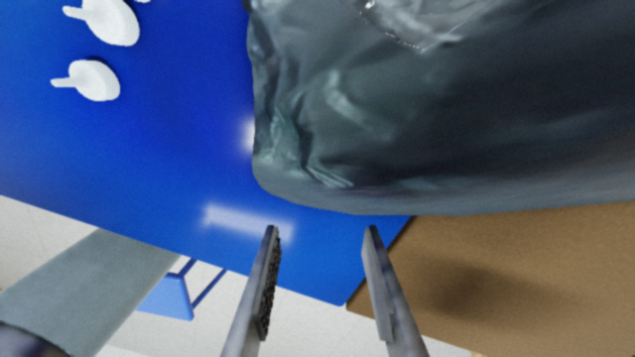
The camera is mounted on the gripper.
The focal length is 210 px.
Prompt: Ranking pixel (532, 137) and the nozzle cap located at (94, 77) by distance from the camera, which comes out farther?
Response: nozzle cap located at (94, 77)

Prompt: Judge whether pixel (502, 5) lies more than 10 inches away from the camera.
Response: No

Prompt: Do you think pixel (421, 189) or pixel (557, 29) is closer to the camera?
Response: pixel (557, 29)

Prompt: What is the depth value of pixel (117, 136) (inches)?
Response: 8.7

Prompt: How far does the camera sit from pixel (60, 185) (inches)?
Response: 10.4

Prompt: How far from the nozzle cap located at (94, 77) is pixel (60, 185) (inches)?
Response: 7.3

Prompt: Guess how far pixel (281, 62) is from the lens. [inches]
Response: 6.0

Prompt: Next, the distance between pixel (421, 189) and pixel (117, 136). [inches]
Response: 12.2

